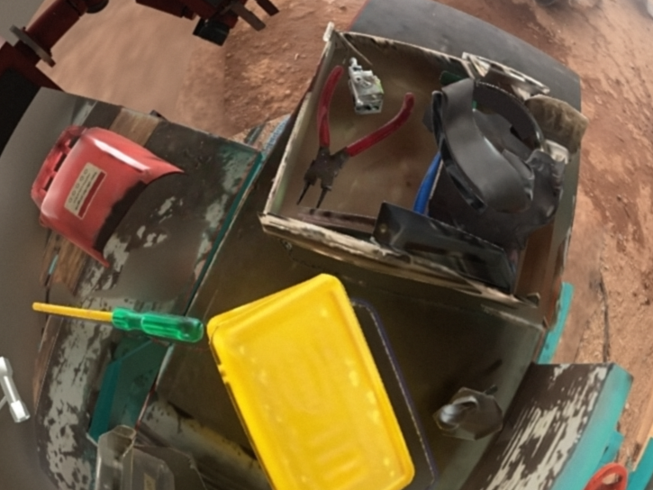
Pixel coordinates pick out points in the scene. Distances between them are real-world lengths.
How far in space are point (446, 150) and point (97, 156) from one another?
0.31 m

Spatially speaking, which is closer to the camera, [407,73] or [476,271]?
[476,271]

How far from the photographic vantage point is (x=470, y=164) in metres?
0.26

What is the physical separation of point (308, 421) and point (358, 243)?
0.14m

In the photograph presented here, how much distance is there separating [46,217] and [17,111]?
0.59 meters

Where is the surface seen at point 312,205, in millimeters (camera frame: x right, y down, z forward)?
(-13, -37, 309)

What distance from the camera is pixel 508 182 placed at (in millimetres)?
240

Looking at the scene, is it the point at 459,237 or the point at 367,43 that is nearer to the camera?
the point at 459,237

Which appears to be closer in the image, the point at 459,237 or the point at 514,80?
the point at 459,237

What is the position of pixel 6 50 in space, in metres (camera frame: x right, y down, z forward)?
(-0.663, -0.443, 0.363)

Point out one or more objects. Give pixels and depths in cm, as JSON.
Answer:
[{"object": "grey metal bracket", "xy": [476, 419], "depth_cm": 20.9}, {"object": "green screwdriver", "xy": [158, 326], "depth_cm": 26.7}, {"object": "red curved cover", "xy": [86, 206], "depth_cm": 23.0}, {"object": "yellow plastic box", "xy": [290, 350], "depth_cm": 22.7}, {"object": "red handled pliers", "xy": [321, 167], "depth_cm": 30.7}, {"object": "black coiled strap", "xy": [513, 175], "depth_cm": 23.6}]

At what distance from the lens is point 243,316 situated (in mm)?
230

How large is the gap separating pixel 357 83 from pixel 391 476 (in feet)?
1.17

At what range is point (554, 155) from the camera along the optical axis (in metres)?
0.27

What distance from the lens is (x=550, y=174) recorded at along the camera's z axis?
0.27 metres

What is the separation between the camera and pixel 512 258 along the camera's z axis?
277 millimetres

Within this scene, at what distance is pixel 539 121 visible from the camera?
26.6 cm

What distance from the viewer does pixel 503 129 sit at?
309mm
